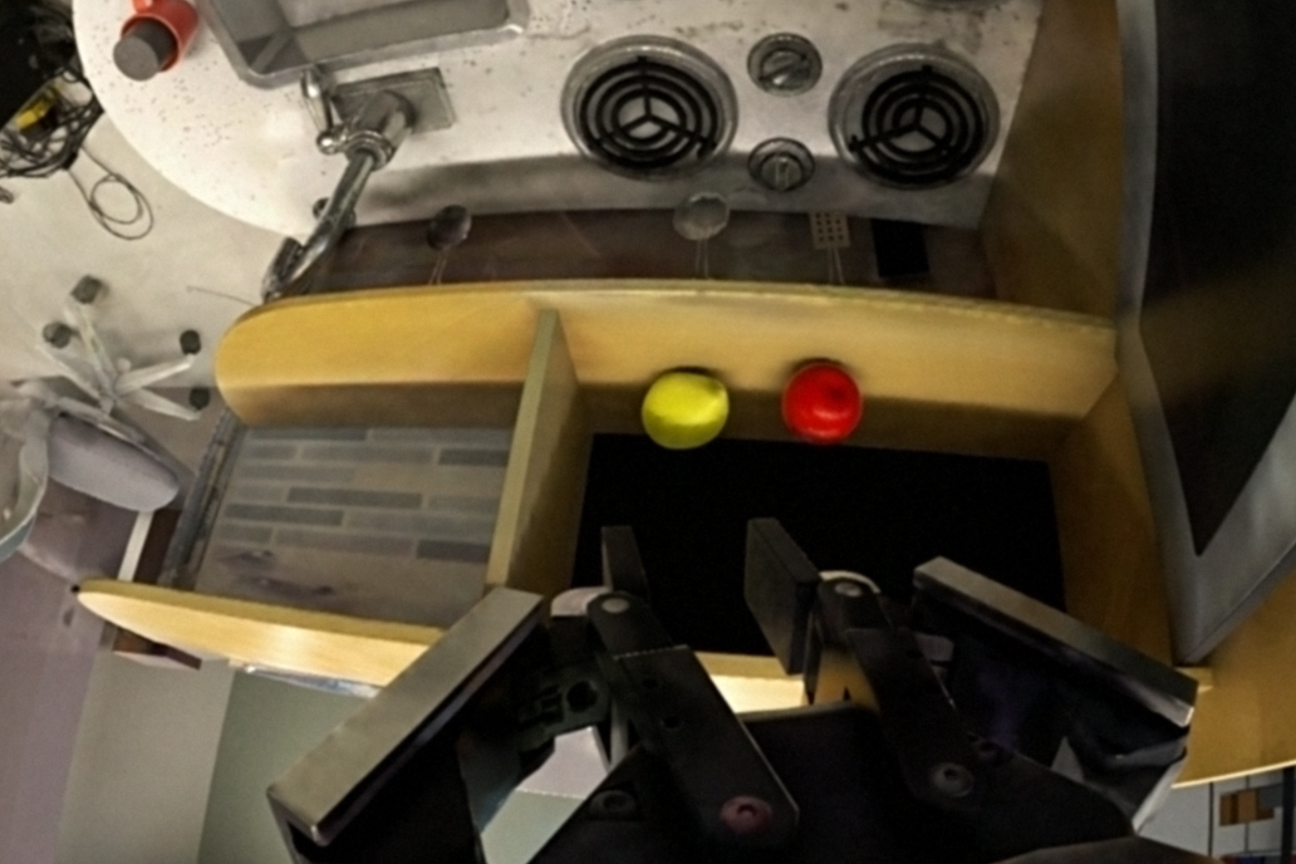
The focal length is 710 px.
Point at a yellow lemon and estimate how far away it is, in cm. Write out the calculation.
Location: (675, 398)
Endpoints: (641, 410), (728, 410)
Apparent size = 728 − 641 = 87 px
Physical size ≈ 4.7 cm
Distance from the camera = focal length × physical size ÷ apparent size = 710 × 4.7 ÷ 87 = 38.4 cm
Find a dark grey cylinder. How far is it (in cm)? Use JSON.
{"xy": [133, 55], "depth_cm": 36.9}
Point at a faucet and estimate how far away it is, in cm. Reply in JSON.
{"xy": [300, 265], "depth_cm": 41.7}
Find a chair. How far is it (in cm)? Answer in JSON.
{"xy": [135, 476], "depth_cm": 166.7}
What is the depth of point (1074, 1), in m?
0.265
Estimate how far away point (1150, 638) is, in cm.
25.4
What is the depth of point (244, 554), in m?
0.461
